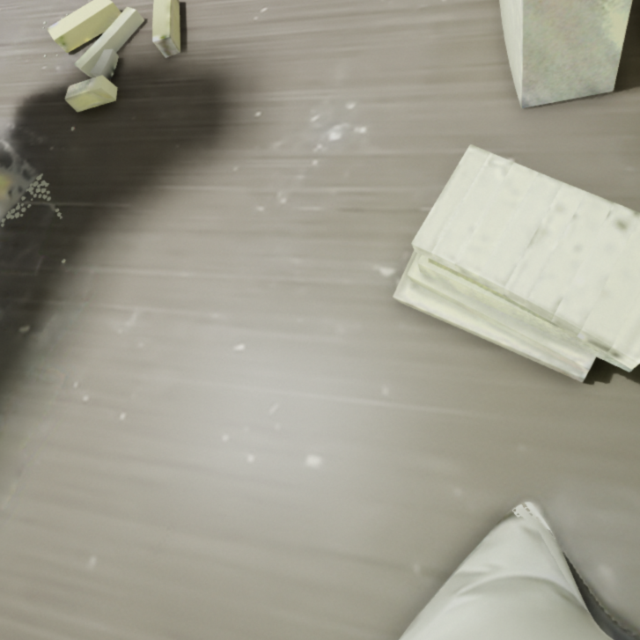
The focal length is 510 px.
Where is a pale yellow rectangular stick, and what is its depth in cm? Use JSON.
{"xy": [67, 28], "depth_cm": 35.1}
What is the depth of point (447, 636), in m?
0.16
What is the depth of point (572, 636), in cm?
14.6
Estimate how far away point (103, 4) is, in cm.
35.0
